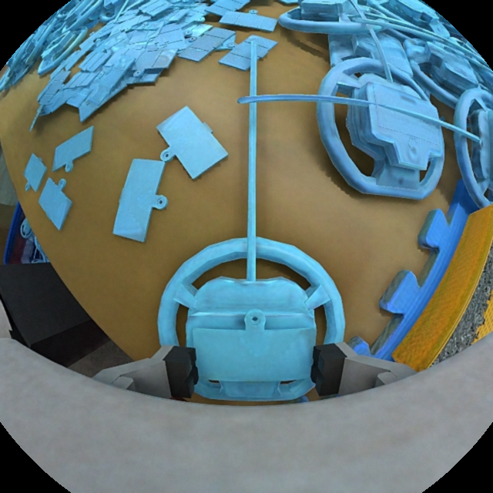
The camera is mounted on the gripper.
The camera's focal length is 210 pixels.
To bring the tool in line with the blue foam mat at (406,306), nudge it right.
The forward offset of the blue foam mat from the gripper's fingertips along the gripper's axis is 21 mm.
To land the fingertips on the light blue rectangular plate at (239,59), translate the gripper 10 mm to the left, 199 mm up and 28 mm forward.
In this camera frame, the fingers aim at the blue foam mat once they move up.
